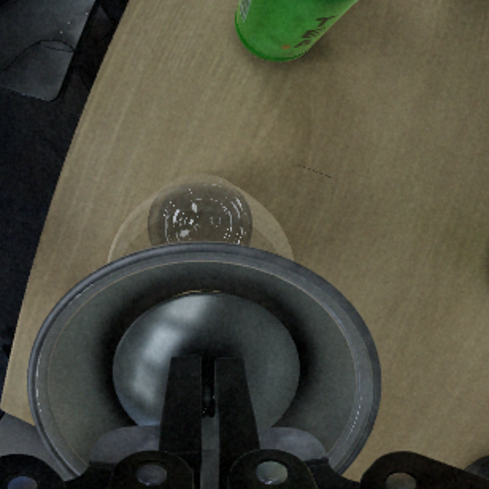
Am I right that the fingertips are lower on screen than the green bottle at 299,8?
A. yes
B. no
A
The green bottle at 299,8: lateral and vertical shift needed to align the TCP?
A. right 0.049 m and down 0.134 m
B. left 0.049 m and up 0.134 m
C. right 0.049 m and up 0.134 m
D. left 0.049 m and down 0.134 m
C
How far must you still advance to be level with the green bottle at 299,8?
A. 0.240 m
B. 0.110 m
B
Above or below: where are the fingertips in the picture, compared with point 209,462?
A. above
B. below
A
